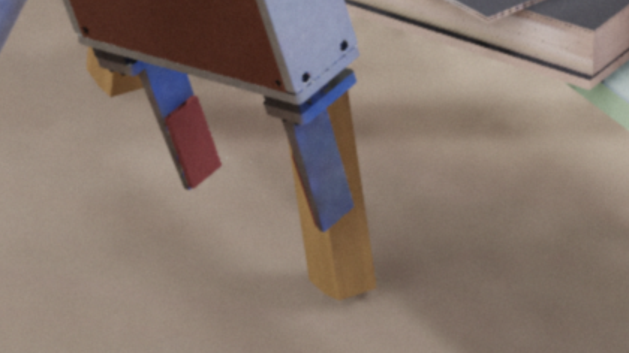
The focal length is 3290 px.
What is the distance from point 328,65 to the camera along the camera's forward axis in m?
1.499

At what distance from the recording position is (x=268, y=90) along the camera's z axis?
150.1 cm

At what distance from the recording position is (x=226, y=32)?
1496 mm

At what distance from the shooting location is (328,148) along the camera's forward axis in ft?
5.078

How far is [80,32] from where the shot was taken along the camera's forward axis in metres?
1.585

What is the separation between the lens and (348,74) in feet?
4.980

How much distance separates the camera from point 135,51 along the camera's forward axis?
1561mm

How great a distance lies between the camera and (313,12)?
1.484 metres
